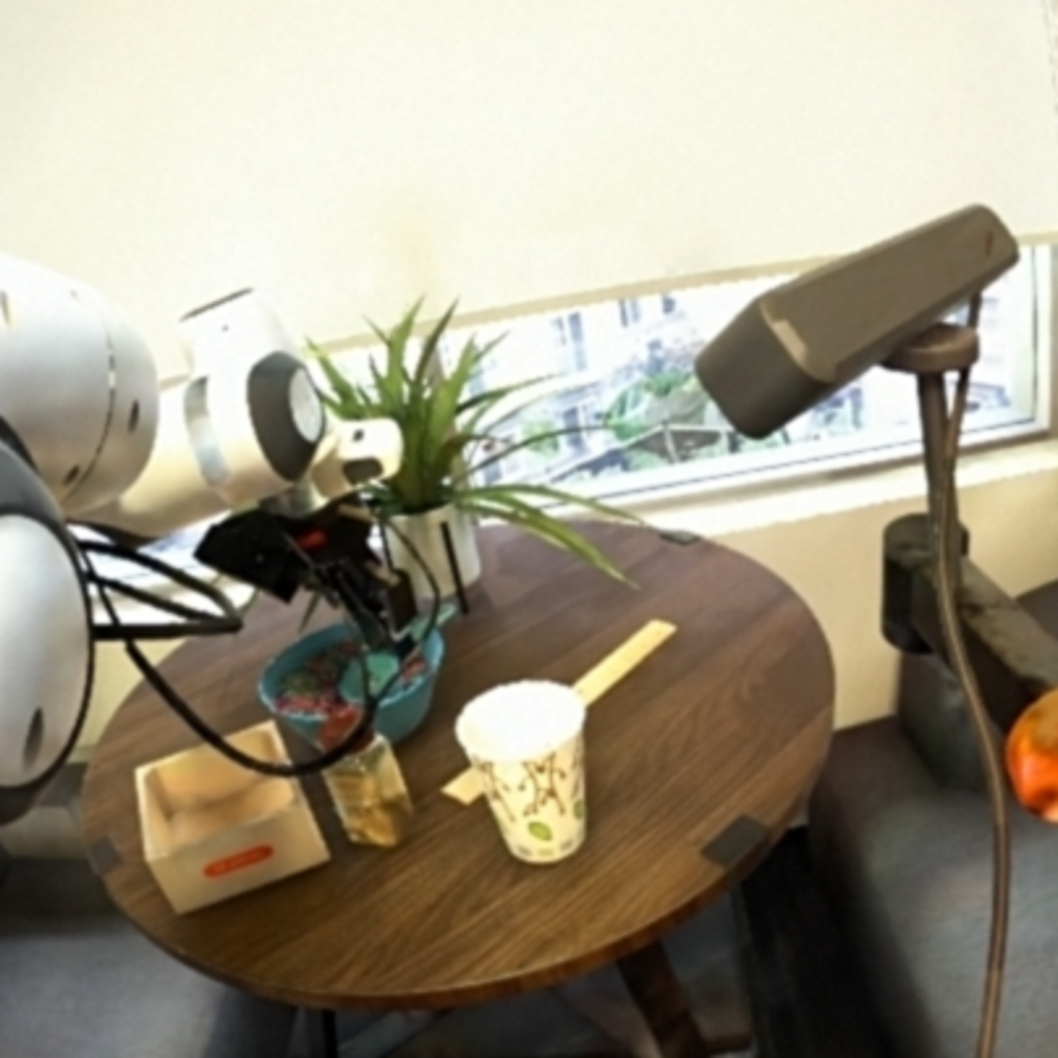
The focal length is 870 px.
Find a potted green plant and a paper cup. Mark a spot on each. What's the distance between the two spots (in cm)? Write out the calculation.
Potted green plant: at (441, 546), depth ≈ 94.2 cm
Paper cup: at (553, 786), depth ≈ 55.3 cm
Gap across the image ≈ 17.5 cm
Depth gap = 94.2 - 55.3 = 38.9 cm
Distance = √(gap across the image² + depth gap²) = √(17.5² + 38.9²) = 42.7 cm
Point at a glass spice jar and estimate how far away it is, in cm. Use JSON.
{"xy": [362, 786], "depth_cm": 60.6}
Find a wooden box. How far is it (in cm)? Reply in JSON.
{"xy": [213, 841], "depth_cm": 57.2}
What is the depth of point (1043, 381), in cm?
154.8
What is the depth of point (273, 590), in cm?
60.3
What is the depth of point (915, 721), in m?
1.482
